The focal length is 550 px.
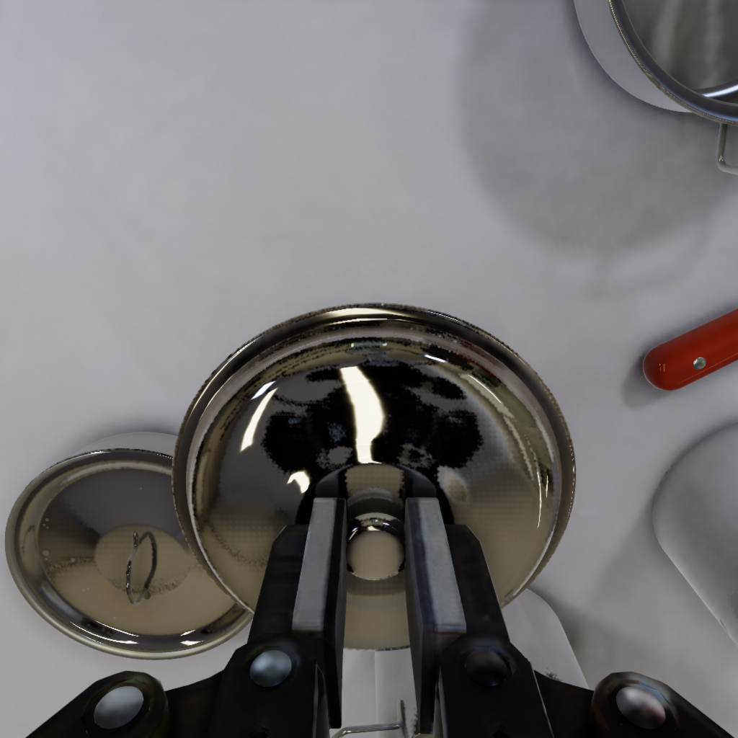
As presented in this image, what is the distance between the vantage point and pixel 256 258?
197 millimetres

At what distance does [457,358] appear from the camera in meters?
0.112

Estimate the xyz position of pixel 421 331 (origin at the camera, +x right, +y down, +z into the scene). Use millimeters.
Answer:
(11, -8, 115)

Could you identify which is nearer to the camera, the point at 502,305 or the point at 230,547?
the point at 230,547

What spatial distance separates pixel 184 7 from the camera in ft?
0.553

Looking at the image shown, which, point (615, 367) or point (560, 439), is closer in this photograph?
point (560, 439)

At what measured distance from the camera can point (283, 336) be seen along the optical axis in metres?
0.116

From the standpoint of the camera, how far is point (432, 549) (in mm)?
96

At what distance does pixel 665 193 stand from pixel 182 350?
182 mm

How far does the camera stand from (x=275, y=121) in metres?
0.181

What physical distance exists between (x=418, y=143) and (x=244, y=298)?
81 mm

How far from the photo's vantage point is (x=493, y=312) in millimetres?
206

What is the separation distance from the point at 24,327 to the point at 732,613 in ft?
0.886

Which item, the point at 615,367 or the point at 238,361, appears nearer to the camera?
the point at 238,361

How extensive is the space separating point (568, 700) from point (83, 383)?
0.651ft

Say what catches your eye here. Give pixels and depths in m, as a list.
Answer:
- small silver pan (35, 602): 0.218 m

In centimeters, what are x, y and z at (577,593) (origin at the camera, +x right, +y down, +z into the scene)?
(9.7, 10.4, 25.6)

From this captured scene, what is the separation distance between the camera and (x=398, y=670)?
0.223 metres
